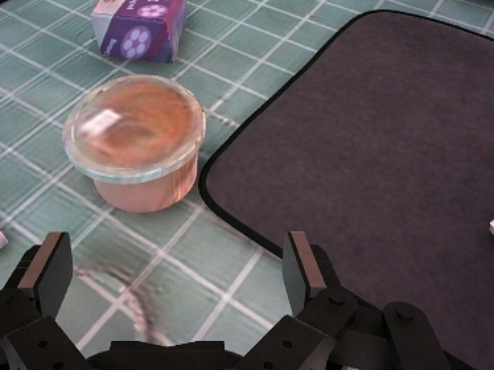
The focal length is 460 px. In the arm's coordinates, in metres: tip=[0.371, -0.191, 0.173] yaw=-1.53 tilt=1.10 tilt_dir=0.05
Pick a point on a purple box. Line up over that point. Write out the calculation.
Purple box: at (145, 33)
Where the gripper would land: (185, 319)
Gap right in the picture ~ -0.036 m
Gap up in the picture ~ 0.226 m
Picture right, in the arm's axes = (cos(yaw), sin(yaw)) = (cos(-1.53), sin(-1.53)) = (0.041, -0.999)
Picture up, in the arm's axes = (-sin(yaw), cos(yaw)) = (0.999, 0.041)
Move = gap right * picture right + gap up * picture up = -0.036 * (0.041, -0.999) + 0.226 * (0.999, 0.041) = (0.224, 0.045) m
Goal = tip + move = (0.371, -0.191) + (0.224, 0.045) = (0.595, -0.146) m
Length of the move = sqrt(0.224**2 + 0.045**2) = 0.228 m
Lined up before moving (within 0.02 m)? 0.228 >= 0.02, so no
